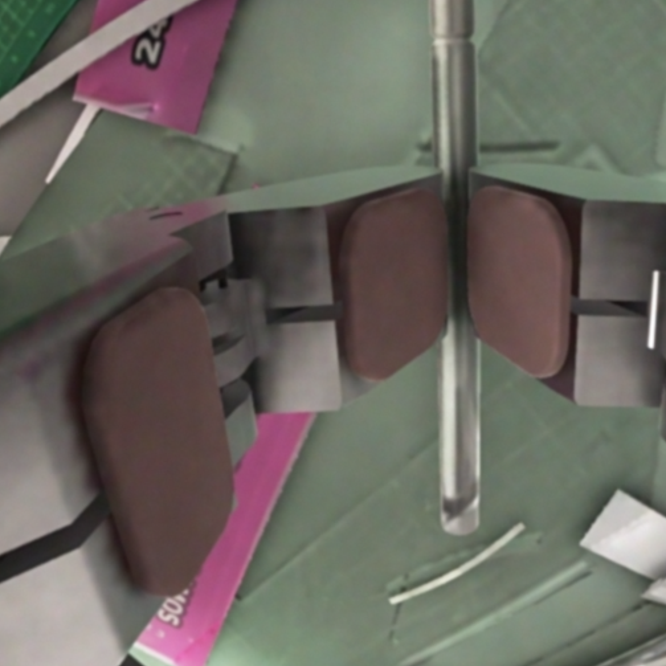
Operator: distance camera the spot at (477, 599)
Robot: about 234 mm
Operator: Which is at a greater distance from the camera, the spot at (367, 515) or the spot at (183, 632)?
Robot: the spot at (183, 632)
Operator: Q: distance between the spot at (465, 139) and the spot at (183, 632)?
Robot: about 231 mm
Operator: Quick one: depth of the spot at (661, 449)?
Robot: about 199 mm
